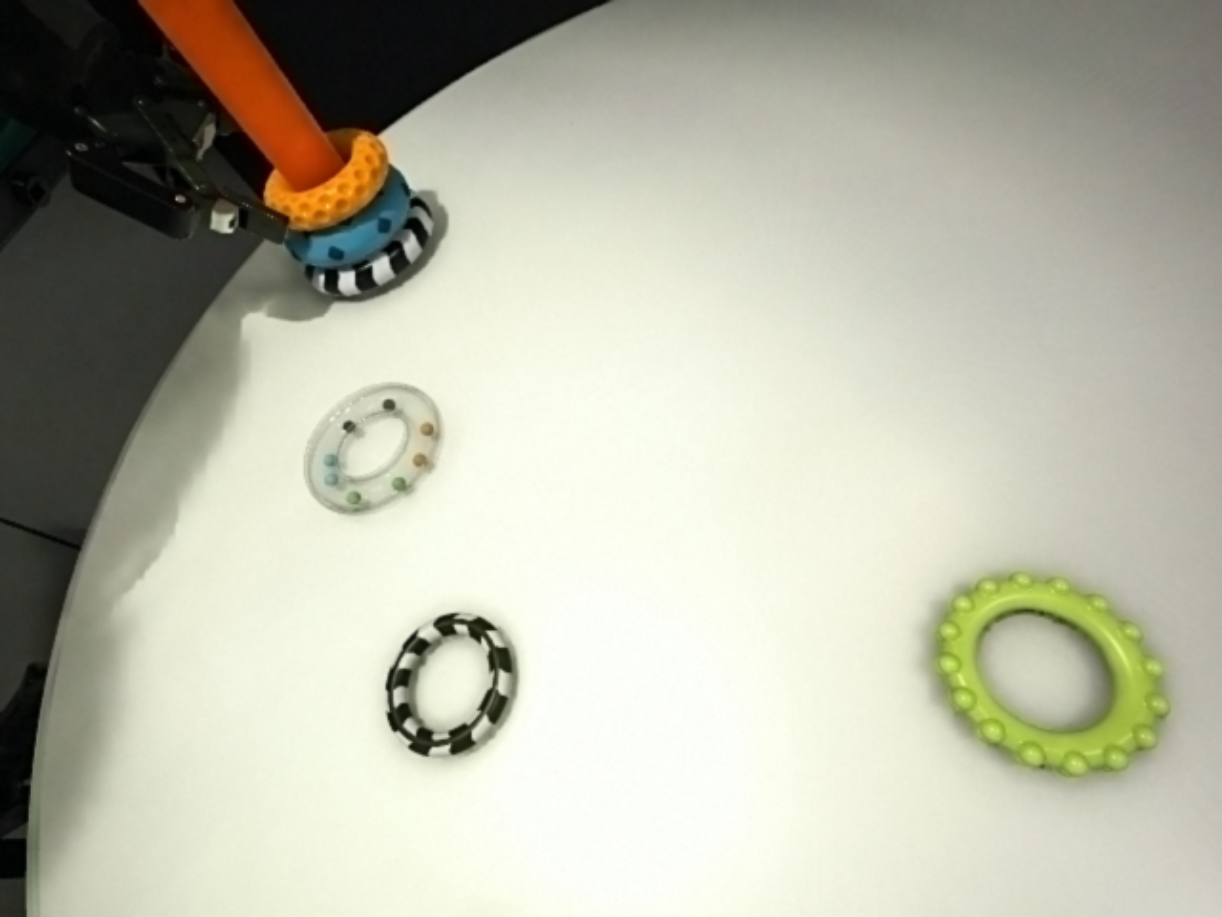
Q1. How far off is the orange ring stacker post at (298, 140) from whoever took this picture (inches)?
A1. 14.1 in

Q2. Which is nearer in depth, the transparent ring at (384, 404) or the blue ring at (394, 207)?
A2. the transparent ring

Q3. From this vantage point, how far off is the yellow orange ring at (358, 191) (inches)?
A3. 14.6 in

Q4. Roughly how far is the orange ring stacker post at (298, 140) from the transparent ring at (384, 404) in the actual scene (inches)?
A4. 7.0 in

